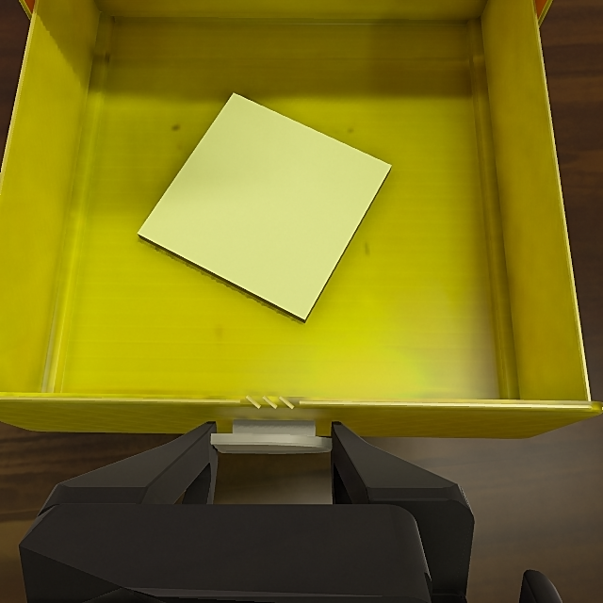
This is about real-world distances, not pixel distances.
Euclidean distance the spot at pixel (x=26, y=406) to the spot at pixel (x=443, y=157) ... 0.190 meters
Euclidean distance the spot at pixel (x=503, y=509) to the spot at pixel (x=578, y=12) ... 0.378 meters
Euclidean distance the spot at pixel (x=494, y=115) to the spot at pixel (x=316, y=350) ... 0.128 meters
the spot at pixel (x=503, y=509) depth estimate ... 0.364 meters
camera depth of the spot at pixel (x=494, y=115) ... 0.266 meters
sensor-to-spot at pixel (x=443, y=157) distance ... 0.267 meters
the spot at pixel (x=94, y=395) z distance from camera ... 0.169 meters
